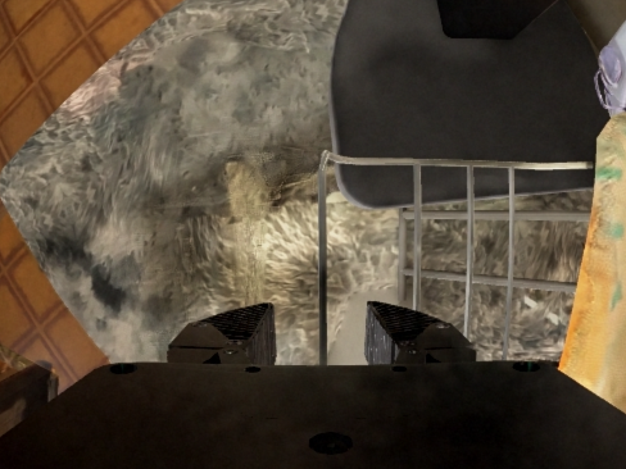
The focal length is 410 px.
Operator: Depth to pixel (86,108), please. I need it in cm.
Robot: 93.8 cm
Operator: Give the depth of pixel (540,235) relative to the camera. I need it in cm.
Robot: 94.5 cm
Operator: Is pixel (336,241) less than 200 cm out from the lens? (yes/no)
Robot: yes
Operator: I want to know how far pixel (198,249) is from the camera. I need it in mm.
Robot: 954 mm
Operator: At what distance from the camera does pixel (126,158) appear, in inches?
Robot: 37.2 in
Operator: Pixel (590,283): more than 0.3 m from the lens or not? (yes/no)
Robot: no
